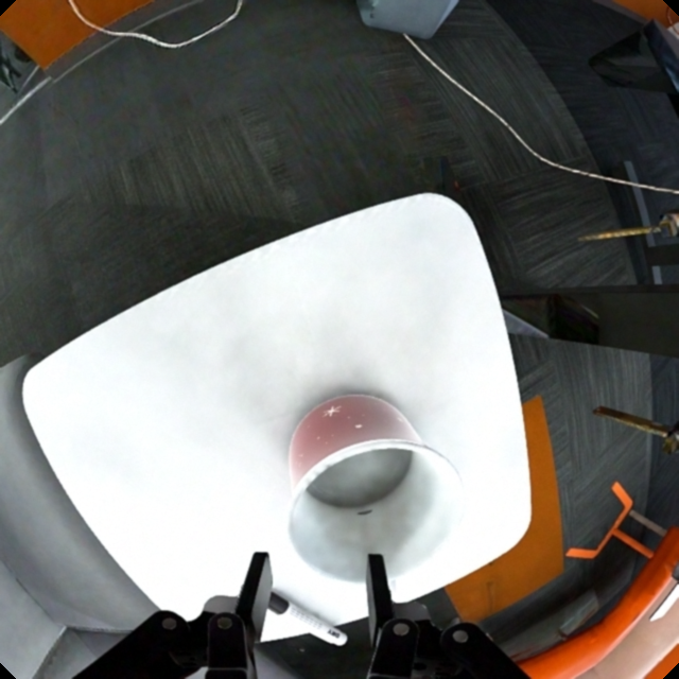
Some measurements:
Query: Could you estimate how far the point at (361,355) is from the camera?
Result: Approximately 22.1cm
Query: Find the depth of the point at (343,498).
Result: Approximately 22.2cm
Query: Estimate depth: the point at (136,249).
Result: Approximately 76.9cm
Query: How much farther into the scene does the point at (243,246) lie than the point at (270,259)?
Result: Approximately 60.2cm
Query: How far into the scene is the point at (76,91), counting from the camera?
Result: Approximately 65.7cm
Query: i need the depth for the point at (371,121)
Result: Approximately 81.3cm
